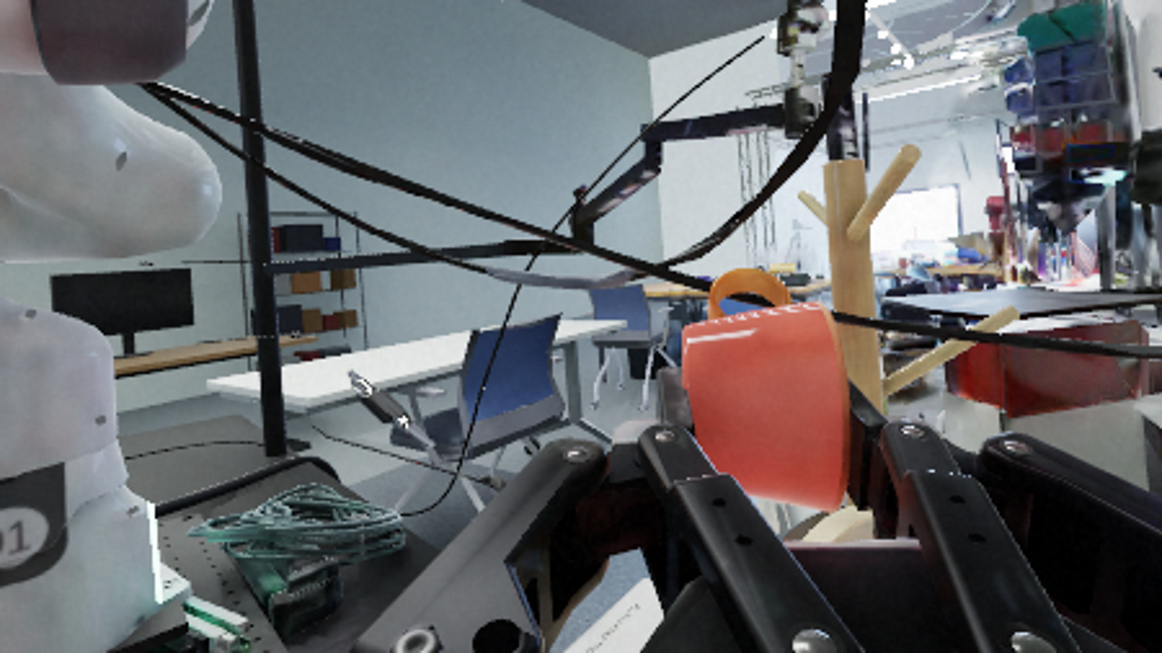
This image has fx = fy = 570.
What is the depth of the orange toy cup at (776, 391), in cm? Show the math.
True size ≈ 4.0 cm
Endpoints: (687, 391), (848, 391)
Size in the image = 848 - 687 = 161 px
Distance = focal length * true size / size in the image = 570 * 4.0 / 161 = 14.2 cm
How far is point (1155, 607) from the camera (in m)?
0.099
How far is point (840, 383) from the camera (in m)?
0.141
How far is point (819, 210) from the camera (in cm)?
36.5
